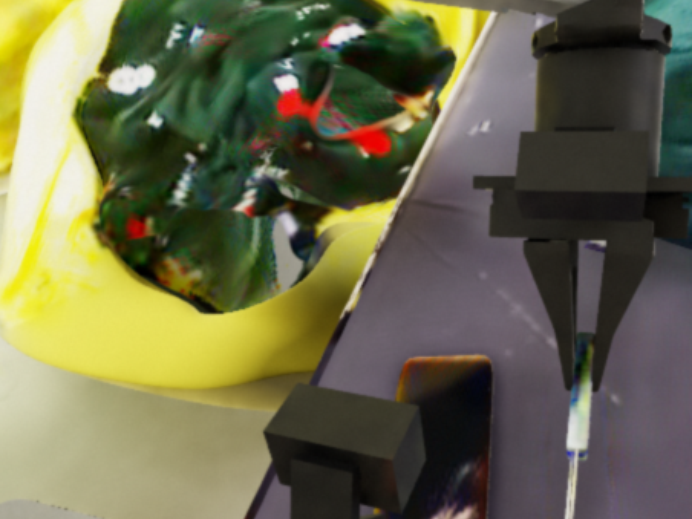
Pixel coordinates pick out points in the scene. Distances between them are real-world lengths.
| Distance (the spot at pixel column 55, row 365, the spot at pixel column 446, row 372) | 85 centimeters |
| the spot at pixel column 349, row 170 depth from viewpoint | 116 centimeters |
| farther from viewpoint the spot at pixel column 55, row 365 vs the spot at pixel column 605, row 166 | The spot at pixel column 55, row 365 |
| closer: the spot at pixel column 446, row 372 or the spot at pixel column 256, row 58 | The spot at pixel column 446, row 372 |
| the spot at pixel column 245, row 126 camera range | 123 centimeters |
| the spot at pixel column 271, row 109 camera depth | 122 centimeters |
